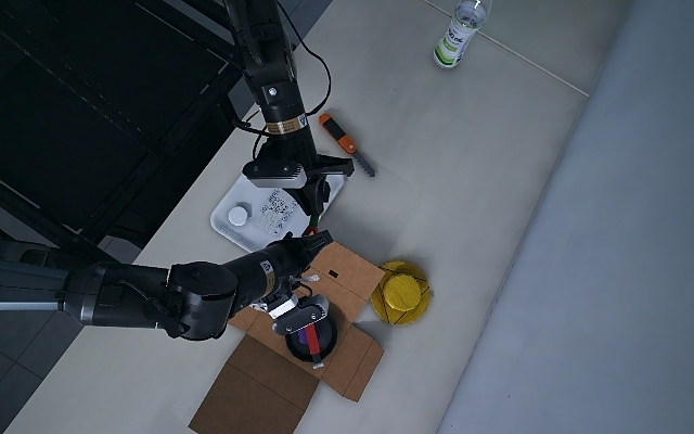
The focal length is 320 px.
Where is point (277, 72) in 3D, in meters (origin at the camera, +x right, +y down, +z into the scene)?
(-0.085, -0.176, 0.393)

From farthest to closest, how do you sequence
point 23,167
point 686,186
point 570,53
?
point 570,53, point 23,167, point 686,186

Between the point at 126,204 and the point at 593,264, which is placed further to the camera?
the point at 126,204

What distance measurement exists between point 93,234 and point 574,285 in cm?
91.3

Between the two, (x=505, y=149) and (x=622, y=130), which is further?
(x=505, y=149)

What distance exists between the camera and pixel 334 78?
78.9 cm

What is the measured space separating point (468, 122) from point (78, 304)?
2.646 ft

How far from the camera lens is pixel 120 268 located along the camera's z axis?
0.956 ft

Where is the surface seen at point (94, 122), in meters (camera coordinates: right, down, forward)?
(-0.562, -0.211, 0.721)

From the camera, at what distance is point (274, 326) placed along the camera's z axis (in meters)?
0.436

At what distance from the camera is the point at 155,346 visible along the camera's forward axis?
63.0 cm

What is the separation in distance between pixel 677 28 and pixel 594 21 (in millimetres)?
292

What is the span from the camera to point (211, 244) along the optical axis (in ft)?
2.230

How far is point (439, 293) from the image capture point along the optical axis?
704mm

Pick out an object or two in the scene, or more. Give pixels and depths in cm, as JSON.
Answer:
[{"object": "letter", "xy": [275, 213], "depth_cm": 70.0}, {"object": "pan", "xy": [315, 356], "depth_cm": 61.6}, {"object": "clear bottle", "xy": [465, 21], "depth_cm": 67.6}, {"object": "hat", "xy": [396, 303], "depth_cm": 64.9}, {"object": "saw", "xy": [324, 122], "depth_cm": 74.0}]

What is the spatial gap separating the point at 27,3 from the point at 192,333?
2.832ft

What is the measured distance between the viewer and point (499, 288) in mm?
719

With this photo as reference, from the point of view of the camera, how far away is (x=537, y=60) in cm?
85.0
